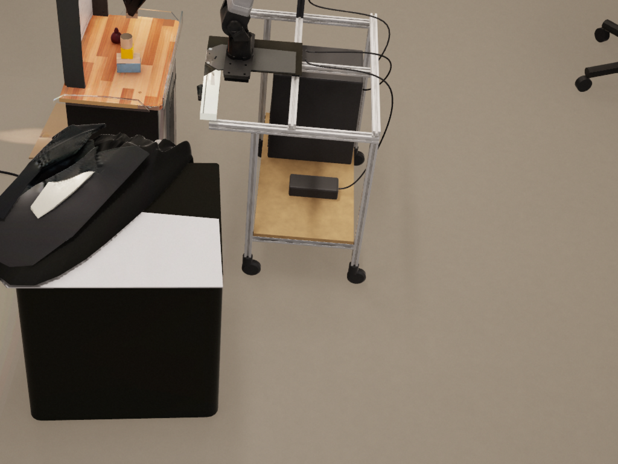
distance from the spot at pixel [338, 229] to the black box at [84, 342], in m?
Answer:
About 0.82m.
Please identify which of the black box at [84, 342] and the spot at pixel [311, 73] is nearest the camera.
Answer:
The nearer one is the black box at [84, 342].
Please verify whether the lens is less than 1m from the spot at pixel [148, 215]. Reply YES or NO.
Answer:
NO
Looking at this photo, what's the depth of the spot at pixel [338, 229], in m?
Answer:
It's 2.79m away.
